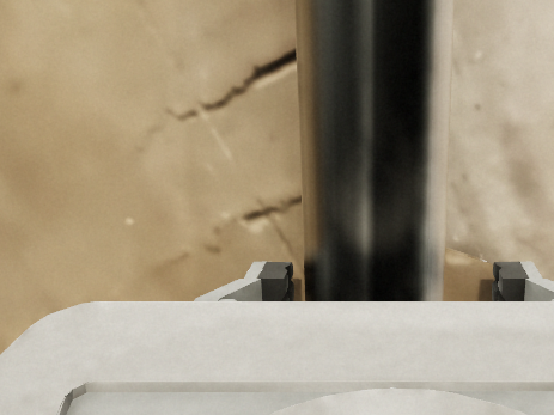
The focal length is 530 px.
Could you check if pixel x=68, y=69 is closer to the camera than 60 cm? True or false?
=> true
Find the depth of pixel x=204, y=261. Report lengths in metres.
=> 0.247 m
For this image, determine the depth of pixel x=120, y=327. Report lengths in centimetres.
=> 15.8 cm
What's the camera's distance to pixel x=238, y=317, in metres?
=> 0.155 m
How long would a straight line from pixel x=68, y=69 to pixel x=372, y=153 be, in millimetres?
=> 133 mm
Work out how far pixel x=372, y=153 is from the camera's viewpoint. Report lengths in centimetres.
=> 16.1 cm
